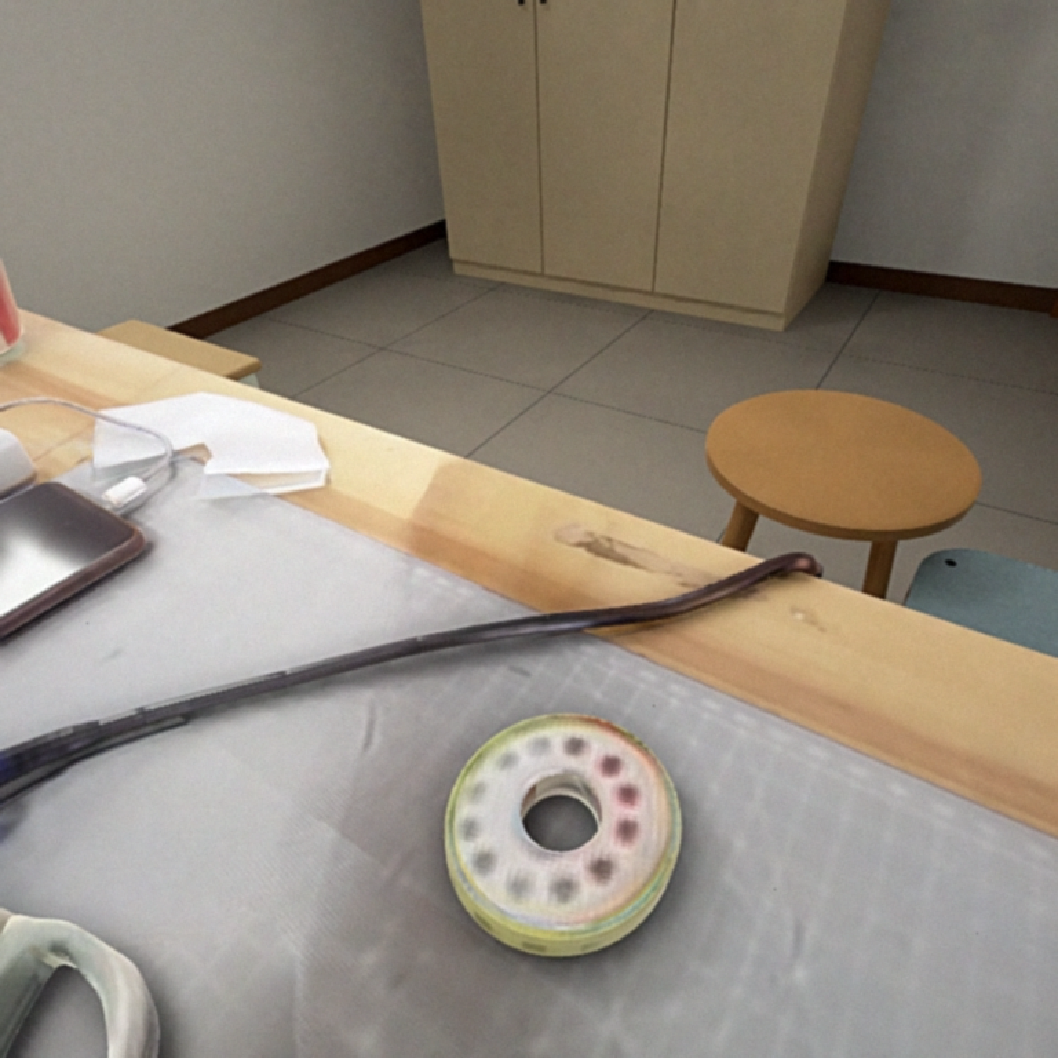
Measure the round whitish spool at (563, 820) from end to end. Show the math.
Actual size ≈ 5.5 cm
Edge pixels: (563, 713), (563, 955)
Size in the image = 955 - 713 = 242 px
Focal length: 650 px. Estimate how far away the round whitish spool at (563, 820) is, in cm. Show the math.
Depth = focal length · actual size / size in the image = 650 · 5.5 / 242 = 14.8 cm
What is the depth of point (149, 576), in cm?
24.7
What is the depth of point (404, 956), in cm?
14.5
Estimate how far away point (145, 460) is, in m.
0.311
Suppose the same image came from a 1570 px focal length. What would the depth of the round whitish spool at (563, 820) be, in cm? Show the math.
Depth = focal length · actual size / size in the image = 1570 · 5.5 / 242 = 35.7 cm
